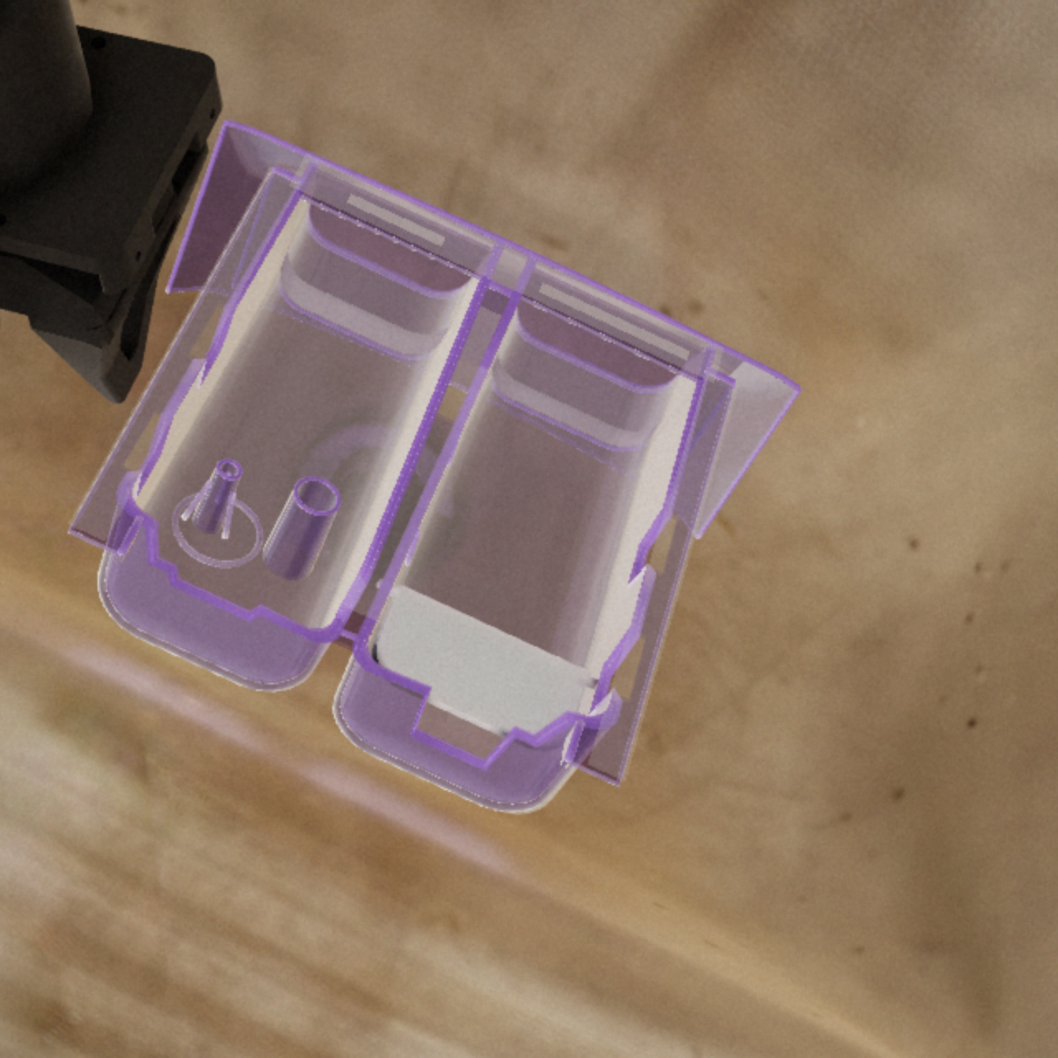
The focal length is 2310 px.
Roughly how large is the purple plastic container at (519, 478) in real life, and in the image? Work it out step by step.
True size ~ 17.8 cm
Opposite edges: (155, 369), (675, 604)
Size in the image = sqrt((675 - 155)**2 + (604 - 369)**2) = 571 px
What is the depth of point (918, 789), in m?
0.77
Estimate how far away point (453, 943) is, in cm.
63.2
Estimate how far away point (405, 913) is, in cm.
63.2
